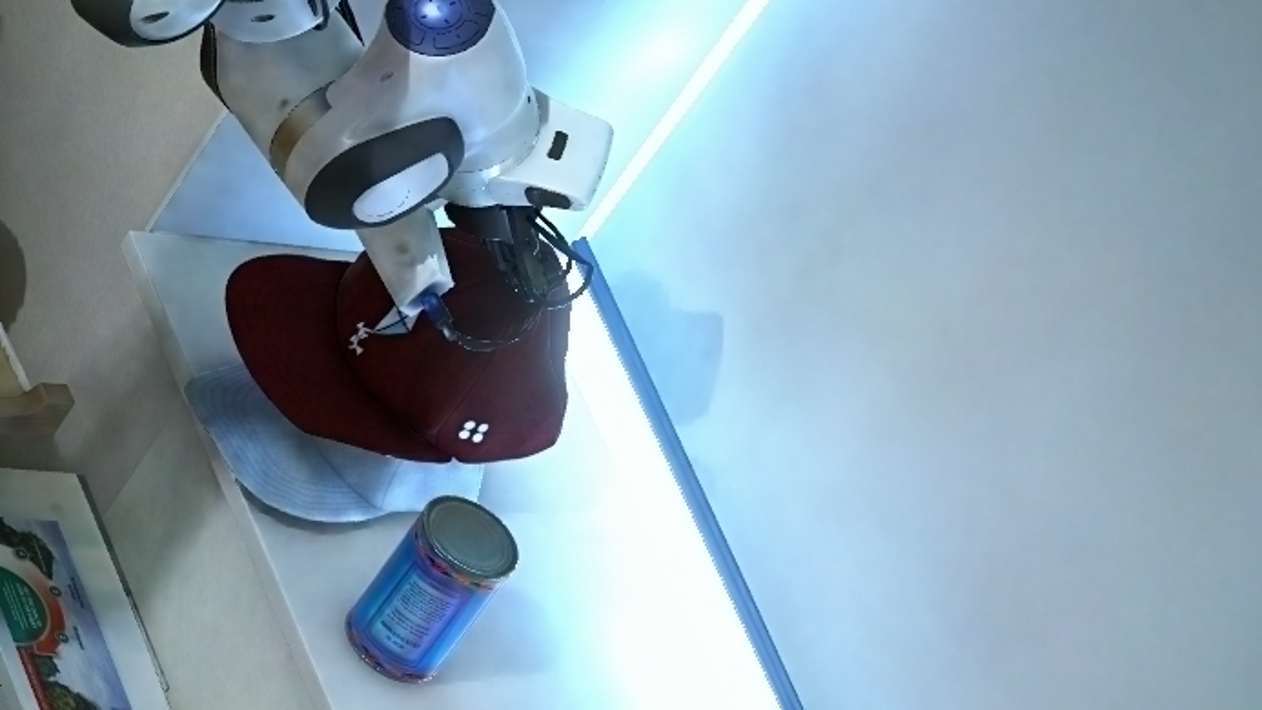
Question: open gripper how much for the blue can at (x=381, y=625)?
Answer: 0.07 m

Question: Along its longest axis, how long is the blue can at (x=381, y=625)?
Answer: 0.13 m

